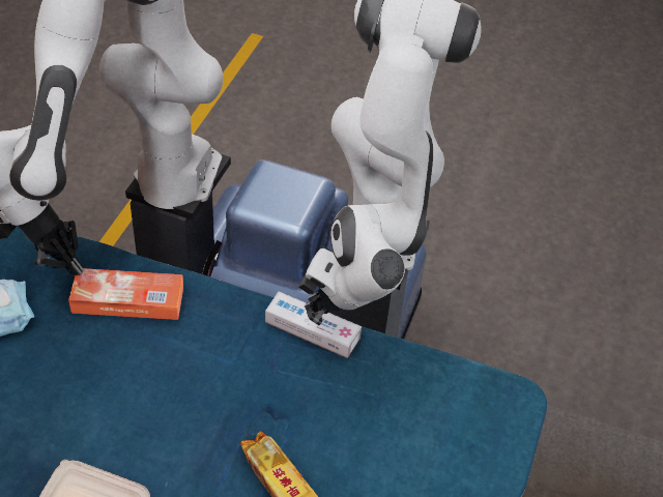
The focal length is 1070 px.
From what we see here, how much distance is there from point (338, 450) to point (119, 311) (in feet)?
1.802

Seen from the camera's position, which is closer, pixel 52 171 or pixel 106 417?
pixel 52 171

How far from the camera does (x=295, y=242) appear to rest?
239.8cm

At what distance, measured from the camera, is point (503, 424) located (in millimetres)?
2110

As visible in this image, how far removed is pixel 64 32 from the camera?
1.880 m

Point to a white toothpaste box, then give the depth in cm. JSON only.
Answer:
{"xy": [336, 340], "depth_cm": 217.4}

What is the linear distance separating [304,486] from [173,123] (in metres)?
0.825

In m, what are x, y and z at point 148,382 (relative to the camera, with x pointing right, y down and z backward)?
(-0.364, 0.267, -2.130)

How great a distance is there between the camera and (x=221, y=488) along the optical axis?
6.508 feet

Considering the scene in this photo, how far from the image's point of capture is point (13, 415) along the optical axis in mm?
2063

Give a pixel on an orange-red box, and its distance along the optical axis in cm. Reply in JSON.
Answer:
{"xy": [143, 286], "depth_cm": 223.6}

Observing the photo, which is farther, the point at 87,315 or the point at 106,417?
the point at 87,315

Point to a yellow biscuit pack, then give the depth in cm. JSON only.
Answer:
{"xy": [284, 483], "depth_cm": 195.1}

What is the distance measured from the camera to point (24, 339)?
7.163ft

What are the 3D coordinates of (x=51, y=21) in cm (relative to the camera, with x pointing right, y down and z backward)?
(-49.2, -39.9, -187.6)

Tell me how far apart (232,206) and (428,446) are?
2.384 ft

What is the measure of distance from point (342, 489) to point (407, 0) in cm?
89.6

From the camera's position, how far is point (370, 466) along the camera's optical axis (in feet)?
6.663

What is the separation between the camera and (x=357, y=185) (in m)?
2.169

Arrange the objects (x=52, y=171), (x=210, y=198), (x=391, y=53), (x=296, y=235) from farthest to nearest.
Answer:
1. (x=210, y=198)
2. (x=296, y=235)
3. (x=52, y=171)
4. (x=391, y=53)
